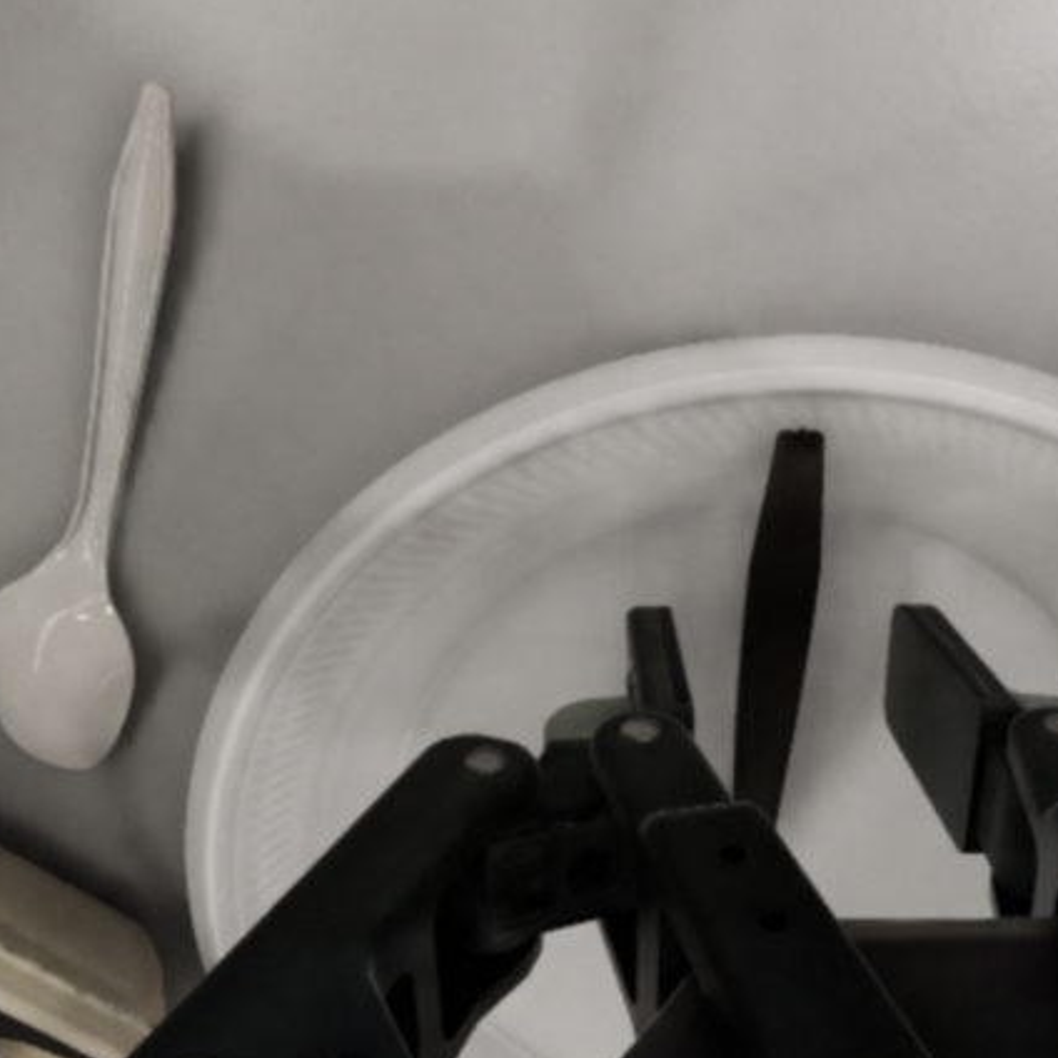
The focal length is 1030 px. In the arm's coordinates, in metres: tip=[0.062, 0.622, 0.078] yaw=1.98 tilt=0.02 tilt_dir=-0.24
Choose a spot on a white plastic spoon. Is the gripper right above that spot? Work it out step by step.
White plastic spoon: pixel (66, 627)
Going straight down, the gripper lands at: (766, 631)
Gap right in the image ~ -0.130 m
Gap up in the image ~ -0.005 m
Image right, in the arm's axes = (cos(yaw), sin(yaw)) = (cos(1.98), sin(1.98)) = (-0.398, 0.917)
Image up, in the arm's axes = (-sin(yaw), cos(yaw)) = (-0.917, -0.398)
Move = gap right * image right + gap up * image up = -0.130 * (-0.398, 0.917) + (-0.005) * (-0.917, -0.398) = (0.056, -0.117) m
Target = tip + move = (0.062, 0.622) + (0.056, -0.117) = (0.118, 0.505) m
Distance to move = sqrt(0.056**2 + (-0.117)**2) = 0.130 m
Lined up (within 0.02 m)? 0.130 >= 0.02, so no
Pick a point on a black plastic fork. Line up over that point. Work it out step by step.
Black plastic fork: pixel (782, 520)
Going straight down, the gripper lands at: (766, 631)
Gap right in the image ~ 0.002 m
Gap up in the image ~ 0.021 m
Image right, in the arm's axes = (cos(yaw), sin(yaw)) = (cos(1.98), sin(1.98)) = (-0.398, 0.917)
Image up, in the arm's axes = (-sin(yaw), cos(yaw)) = (-0.917, -0.398)
Move = gap right * image right + gap up * image up = 0.002 * (-0.398, 0.917) + 0.021 * (-0.917, -0.398) = (-0.020, -0.007) m
Target = tip + move = (0.062, 0.622) + (-0.020, -0.007) = (0.042, 0.615) m
Distance to move = sqrt((-0.020)**2 + (-0.007)**2) = 0.021 m
Already lined up (within 0.02 m)? 0.021 >= 0.02, so no
